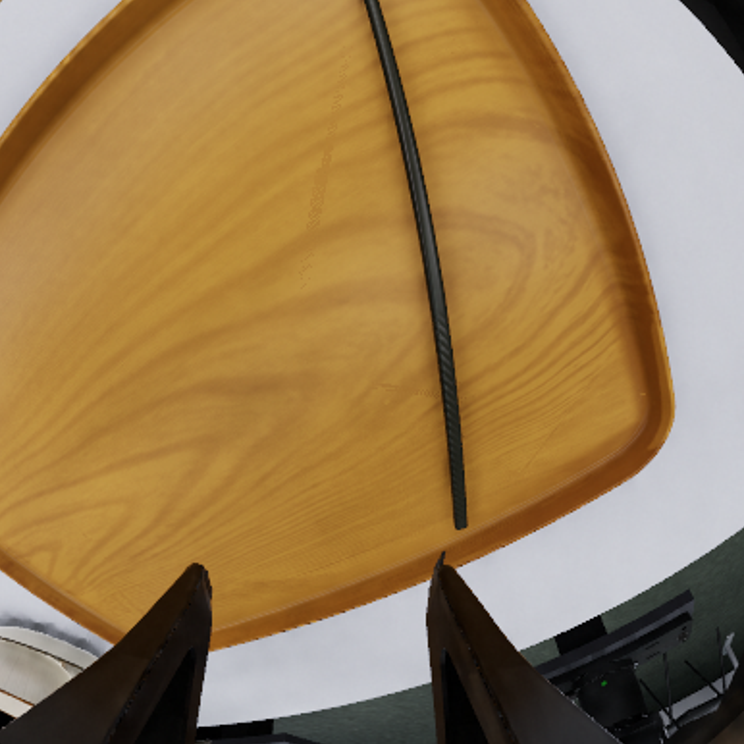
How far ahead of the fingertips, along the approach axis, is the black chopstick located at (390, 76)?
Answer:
7.0 cm.
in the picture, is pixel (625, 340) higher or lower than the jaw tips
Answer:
In the picture, pixel (625, 340) appears higher than the jaw tips.
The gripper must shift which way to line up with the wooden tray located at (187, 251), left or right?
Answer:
I'd say left.
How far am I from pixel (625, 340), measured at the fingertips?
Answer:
I estimate 14.9 cm.
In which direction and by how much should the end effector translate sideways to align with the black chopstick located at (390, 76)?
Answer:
My estimate is 1.7 cm to the right.
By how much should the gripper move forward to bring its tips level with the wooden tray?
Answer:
Roughly 7.7 cm ahead of the tips.
